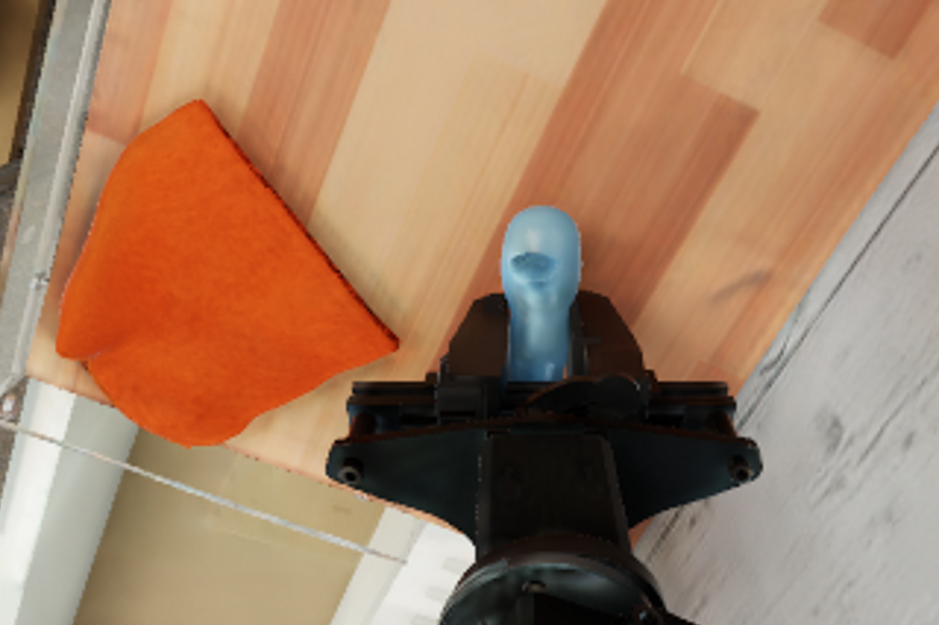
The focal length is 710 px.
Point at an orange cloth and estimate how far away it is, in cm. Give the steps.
Pixel: (171, 312)
Edges: (102, 192), (278, 407)
Span in pixels = √((278 - 102)² + (407 - 192)²) = 278 px
Real span ≈ 9.6 cm
Depth = focal length · real span / span in pixels = 710 · 9.6 / 278 = 24.5 cm
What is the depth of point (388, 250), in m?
0.247
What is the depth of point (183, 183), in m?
0.230
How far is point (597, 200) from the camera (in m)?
0.239
